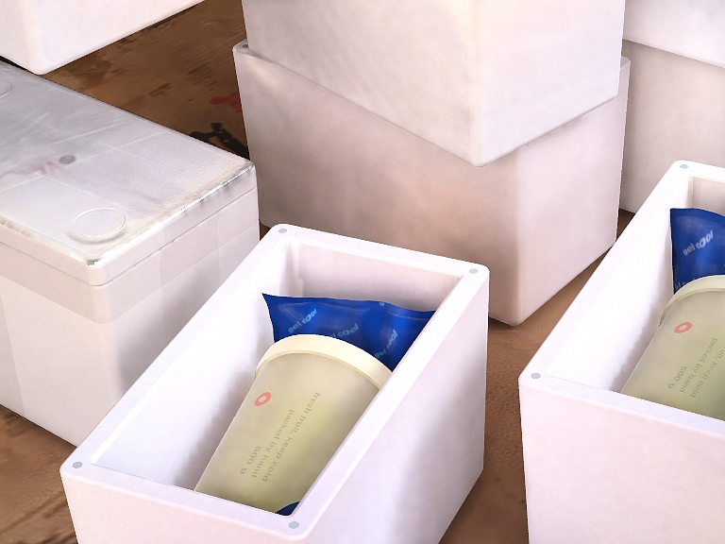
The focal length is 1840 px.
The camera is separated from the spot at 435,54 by 1168 millimeters.
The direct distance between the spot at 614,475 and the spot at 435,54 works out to 309 millimeters.
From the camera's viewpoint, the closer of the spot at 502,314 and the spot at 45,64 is the spot at 45,64.
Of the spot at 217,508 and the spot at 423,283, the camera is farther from the spot at 423,283.
